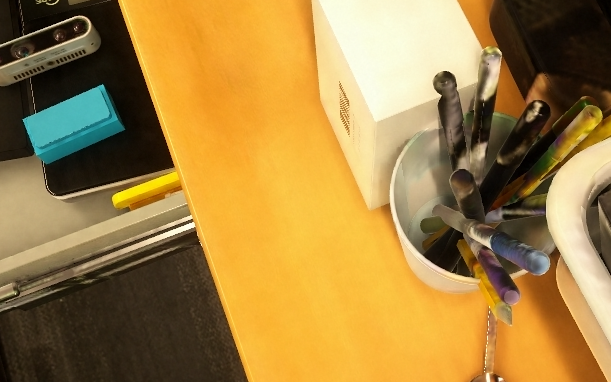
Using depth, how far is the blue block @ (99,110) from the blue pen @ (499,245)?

approx. 362mm

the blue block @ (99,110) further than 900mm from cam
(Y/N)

N

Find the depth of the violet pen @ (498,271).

approx. 309mm

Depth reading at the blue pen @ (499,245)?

approx. 305mm

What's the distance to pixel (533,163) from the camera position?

approx. 336mm

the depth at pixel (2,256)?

approx. 598mm

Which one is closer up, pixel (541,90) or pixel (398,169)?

pixel (398,169)

